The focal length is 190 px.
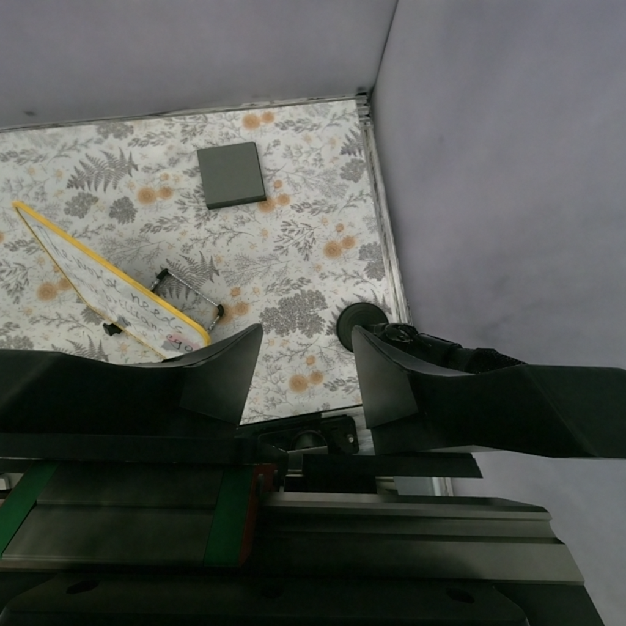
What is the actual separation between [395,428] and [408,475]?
0.02 m

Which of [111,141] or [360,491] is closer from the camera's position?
[360,491]

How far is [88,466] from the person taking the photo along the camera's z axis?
0.075ft

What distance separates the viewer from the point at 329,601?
0.061 ft

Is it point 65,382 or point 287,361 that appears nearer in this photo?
point 65,382

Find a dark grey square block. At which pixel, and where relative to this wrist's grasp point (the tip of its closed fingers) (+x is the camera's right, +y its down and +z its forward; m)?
(228, 176), offset (-0.180, -0.302, 0.267)

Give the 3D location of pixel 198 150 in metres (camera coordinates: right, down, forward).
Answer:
(-0.249, -0.356, 0.409)

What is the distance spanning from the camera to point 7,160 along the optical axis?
1.338ft

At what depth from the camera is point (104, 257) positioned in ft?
1.32

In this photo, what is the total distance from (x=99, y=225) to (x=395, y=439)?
64.4 centimetres

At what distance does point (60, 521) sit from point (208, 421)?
0.217 feet

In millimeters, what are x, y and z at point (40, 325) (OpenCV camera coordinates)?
(-567, 26, 389)

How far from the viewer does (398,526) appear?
2.5 centimetres

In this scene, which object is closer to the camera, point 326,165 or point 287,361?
point 287,361

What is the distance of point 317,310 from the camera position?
0.41 metres

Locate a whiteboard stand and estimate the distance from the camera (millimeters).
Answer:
(161, 277), 396 millimeters

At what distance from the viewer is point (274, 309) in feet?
1.35

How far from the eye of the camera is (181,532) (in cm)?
2.0
